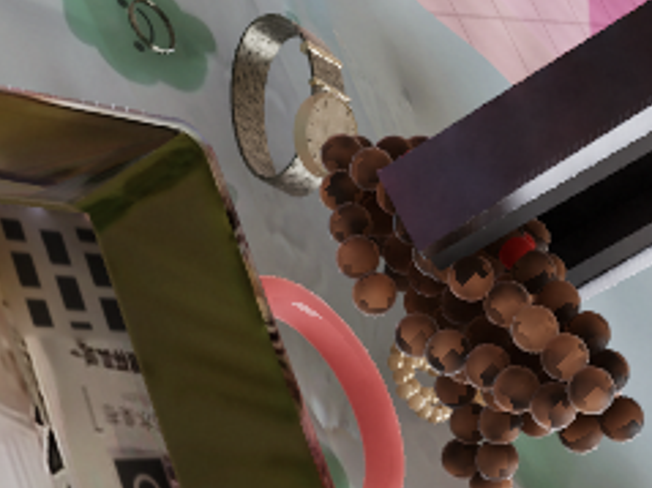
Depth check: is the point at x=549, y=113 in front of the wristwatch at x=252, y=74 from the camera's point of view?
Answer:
yes
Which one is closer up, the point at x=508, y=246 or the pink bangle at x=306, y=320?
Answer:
The point at x=508, y=246 is the nearer one.
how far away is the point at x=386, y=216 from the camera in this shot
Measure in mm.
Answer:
The camera is 440 millimetres from the point at x=386, y=216.
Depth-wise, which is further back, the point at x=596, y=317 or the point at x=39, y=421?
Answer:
The point at x=39, y=421 is the more distant one.
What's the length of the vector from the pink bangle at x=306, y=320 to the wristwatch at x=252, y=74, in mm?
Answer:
roughly 96 millimetres
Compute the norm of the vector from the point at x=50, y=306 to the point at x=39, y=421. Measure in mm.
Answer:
The distance is about 38 millimetres.
